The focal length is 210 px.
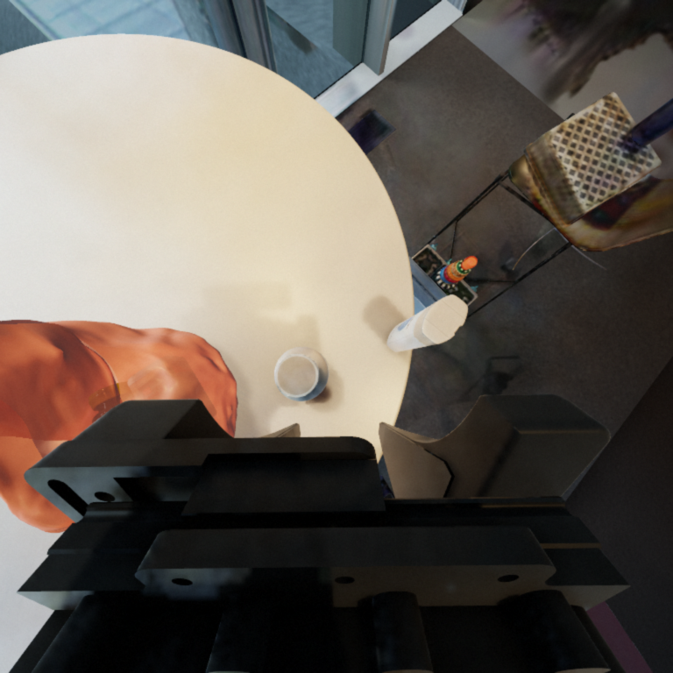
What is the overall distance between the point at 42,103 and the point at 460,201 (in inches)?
75.34

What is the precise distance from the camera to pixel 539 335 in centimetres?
141.4

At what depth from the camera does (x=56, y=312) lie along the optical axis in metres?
0.287

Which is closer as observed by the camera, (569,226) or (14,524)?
(14,524)

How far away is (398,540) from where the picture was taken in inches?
1.00

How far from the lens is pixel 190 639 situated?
0.093ft

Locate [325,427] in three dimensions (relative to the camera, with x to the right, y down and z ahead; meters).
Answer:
(-0.014, 0.120, 0.275)

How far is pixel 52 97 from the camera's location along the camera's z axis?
1.072 ft

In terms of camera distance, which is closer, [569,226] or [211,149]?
[211,149]

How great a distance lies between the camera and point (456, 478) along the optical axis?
6.0 cm

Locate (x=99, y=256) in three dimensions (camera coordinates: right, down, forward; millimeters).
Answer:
(-340, -115, 298)

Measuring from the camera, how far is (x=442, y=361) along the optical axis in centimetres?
136.3

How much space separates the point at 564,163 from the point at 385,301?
2.940 feet

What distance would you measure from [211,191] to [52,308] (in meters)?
0.274

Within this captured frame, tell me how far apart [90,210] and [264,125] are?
0.947 feet

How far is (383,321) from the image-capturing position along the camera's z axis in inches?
11.53

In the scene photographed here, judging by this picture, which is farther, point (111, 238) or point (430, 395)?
point (430, 395)
